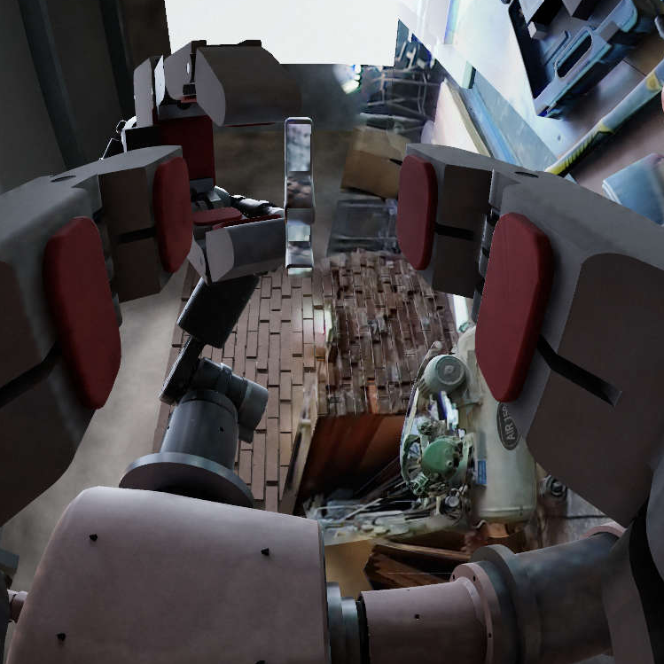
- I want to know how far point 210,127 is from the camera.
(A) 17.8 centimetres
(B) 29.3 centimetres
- (B) 29.3 centimetres
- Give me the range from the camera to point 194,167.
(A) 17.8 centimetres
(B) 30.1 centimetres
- (B) 30.1 centimetres
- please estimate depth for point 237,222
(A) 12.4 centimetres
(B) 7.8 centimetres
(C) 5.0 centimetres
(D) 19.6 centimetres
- (D) 19.6 centimetres
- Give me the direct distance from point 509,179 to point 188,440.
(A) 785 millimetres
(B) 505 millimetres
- (B) 505 millimetres
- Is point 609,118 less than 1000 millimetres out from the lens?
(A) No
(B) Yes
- (B) Yes
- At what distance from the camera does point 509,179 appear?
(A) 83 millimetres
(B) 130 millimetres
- (A) 83 millimetres
